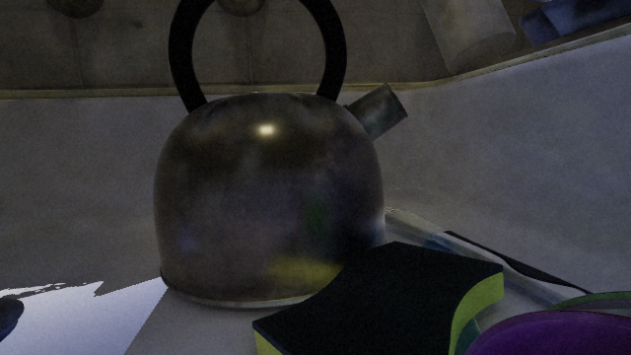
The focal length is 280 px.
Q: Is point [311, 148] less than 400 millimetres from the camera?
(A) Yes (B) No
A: (A)
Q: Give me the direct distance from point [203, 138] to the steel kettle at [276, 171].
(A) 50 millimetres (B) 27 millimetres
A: (A)
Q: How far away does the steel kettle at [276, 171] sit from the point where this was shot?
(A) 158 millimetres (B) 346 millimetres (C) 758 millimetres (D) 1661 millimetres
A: (A)
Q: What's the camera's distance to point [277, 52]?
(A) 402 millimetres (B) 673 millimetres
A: (A)
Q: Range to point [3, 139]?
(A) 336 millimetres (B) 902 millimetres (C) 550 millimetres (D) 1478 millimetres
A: (A)
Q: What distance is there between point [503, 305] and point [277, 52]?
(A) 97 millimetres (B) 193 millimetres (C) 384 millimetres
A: (C)
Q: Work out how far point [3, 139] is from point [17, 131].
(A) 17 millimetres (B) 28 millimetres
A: (A)
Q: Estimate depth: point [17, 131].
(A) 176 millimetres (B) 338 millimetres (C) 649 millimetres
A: (B)
